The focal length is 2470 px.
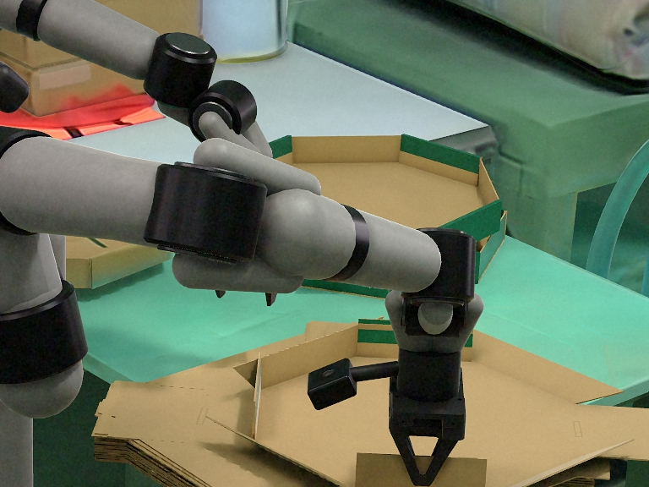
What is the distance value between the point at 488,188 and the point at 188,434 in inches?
26.73

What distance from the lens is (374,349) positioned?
2590 mm

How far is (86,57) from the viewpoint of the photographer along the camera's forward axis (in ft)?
8.170

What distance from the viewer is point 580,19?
334.3cm

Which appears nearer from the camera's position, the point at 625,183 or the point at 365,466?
the point at 365,466

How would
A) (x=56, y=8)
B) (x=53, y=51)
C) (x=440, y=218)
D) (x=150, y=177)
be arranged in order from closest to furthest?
(x=150, y=177), (x=56, y=8), (x=440, y=218), (x=53, y=51)

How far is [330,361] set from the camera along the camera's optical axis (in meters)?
2.568

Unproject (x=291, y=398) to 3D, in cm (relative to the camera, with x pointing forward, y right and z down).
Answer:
(248.7, -3.4, 15.6)

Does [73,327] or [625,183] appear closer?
[73,327]

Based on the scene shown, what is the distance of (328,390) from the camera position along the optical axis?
2234 millimetres

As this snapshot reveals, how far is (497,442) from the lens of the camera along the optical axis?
94.87 inches

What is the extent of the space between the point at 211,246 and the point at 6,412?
0.431m

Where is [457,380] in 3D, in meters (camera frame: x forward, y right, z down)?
(2.238, 0.120, 0.124)

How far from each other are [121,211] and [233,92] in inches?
21.67

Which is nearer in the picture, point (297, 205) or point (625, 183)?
point (297, 205)

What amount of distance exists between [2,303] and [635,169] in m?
1.428

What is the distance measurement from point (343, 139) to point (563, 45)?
18.31 inches

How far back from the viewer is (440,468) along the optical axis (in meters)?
2.281

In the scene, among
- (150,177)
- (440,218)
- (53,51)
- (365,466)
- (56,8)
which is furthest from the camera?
(53,51)

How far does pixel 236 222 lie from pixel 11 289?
279 millimetres

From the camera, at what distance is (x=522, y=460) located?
2.375 m

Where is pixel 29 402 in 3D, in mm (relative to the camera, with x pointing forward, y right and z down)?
(2119, -253, 137)

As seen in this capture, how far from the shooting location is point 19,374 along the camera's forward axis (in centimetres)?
209.9
